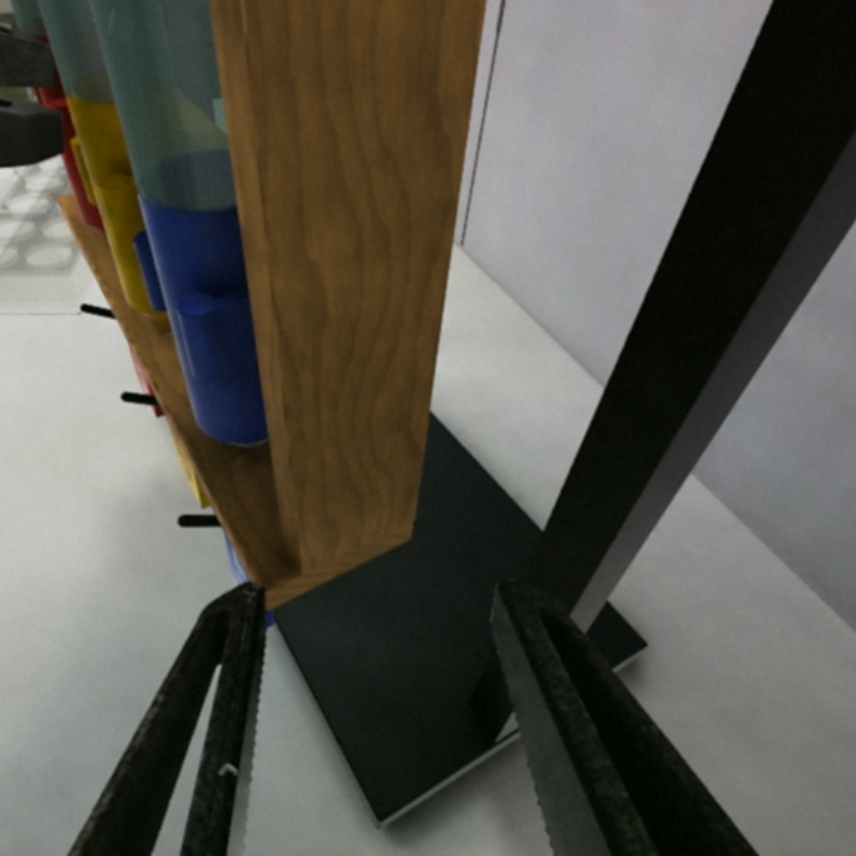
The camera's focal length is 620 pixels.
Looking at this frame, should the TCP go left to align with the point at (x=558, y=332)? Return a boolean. false
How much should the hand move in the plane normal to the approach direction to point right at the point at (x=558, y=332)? Right by 140 millimeters, down by 56 millimeters.
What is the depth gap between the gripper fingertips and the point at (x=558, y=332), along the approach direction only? About 316 millimeters.
